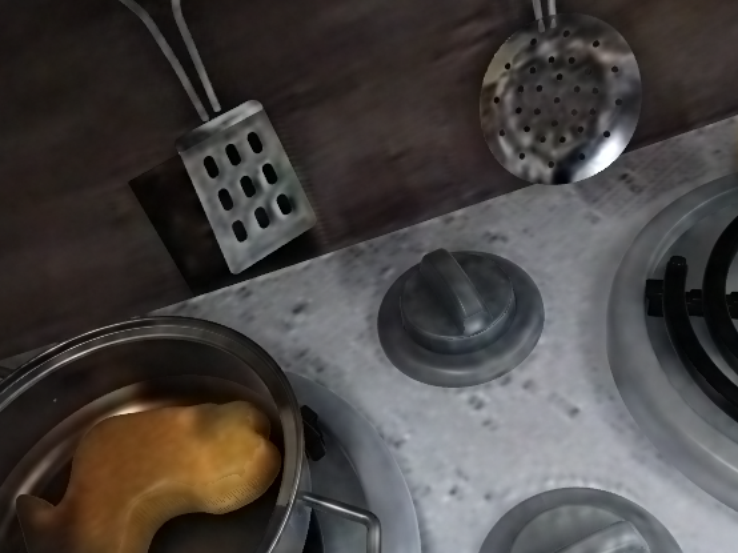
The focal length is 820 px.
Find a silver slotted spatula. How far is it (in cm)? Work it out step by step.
Position in the image: (216, 143)
Opposite edges: (213, 120), (275, 249)
Apparent size = √((275 − 213)² + (249 − 120)²) = 143 px
Real size ≈ 4.3 cm
Depth = focal length × real size ÷ apparent size = 820 × 4.3 ÷ 143 = 24.7 cm
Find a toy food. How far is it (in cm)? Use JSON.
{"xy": [132, 488], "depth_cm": 20.0}
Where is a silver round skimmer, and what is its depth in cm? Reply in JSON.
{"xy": [612, 81], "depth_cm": 26.0}
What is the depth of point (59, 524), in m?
0.199
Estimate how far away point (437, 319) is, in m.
0.253
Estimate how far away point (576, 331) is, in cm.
25.6
